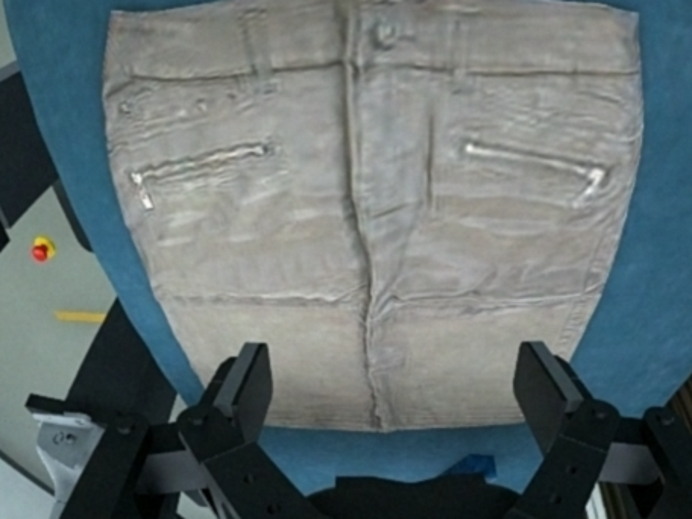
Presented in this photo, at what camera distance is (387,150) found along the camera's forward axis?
0.28 metres

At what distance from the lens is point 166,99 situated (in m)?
0.26

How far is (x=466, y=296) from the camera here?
35.0cm

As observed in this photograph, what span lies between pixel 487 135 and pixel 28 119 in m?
0.45

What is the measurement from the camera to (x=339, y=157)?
0.28 m

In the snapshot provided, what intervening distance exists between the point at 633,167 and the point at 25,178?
0.57 metres

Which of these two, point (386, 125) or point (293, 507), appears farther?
point (386, 125)

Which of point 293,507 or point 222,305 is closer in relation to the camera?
point 293,507

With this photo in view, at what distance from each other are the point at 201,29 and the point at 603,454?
11.11 inches

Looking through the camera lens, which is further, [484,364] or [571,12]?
[484,364]

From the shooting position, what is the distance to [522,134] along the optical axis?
10.24 inches

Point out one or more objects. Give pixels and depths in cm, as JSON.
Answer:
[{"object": "tan skirt", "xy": [472, 131], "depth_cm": 26.4}]

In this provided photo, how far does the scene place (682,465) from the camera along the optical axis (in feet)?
0.21

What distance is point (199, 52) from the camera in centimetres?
23.6

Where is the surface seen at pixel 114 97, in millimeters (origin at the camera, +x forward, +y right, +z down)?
(255, -164, -116)

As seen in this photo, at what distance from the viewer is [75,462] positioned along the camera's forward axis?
504mm

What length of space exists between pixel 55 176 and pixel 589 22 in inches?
21.04

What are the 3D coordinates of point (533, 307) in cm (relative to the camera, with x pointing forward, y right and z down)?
(35.6, 17.0, 4.2)
